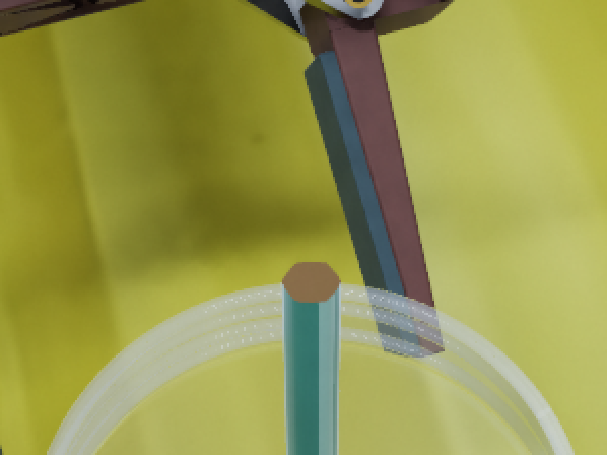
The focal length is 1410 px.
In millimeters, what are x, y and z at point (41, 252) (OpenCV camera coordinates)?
(-75, 7, 404)

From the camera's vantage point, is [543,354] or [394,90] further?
[394,90]

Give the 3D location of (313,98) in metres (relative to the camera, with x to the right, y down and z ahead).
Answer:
(0.002, -0.026, 0.280)

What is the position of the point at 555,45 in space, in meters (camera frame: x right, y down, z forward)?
(0.080, -0.058, 0.446)

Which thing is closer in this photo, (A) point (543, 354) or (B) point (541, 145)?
(A) point (543, 354)

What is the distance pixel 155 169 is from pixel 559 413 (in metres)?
0.139

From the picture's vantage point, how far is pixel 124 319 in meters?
0.390

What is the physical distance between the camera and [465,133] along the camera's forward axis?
42.6 centimetres

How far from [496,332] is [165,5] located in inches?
6.23

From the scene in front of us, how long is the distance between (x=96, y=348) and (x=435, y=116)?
0.414 feet

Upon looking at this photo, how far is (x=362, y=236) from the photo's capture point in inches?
10.67

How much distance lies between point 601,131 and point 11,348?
0.186 m

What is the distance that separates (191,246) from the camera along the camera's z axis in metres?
0.404

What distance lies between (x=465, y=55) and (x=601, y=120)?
1.89 inches

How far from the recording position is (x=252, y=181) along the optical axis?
0.417 m

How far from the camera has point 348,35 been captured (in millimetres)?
264

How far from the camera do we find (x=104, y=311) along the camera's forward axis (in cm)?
39.2

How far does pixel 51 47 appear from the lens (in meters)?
0.449

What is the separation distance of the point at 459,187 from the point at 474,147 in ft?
0.053

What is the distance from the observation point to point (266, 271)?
39.9 cm

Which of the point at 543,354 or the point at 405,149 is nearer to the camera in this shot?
the point at 543,354
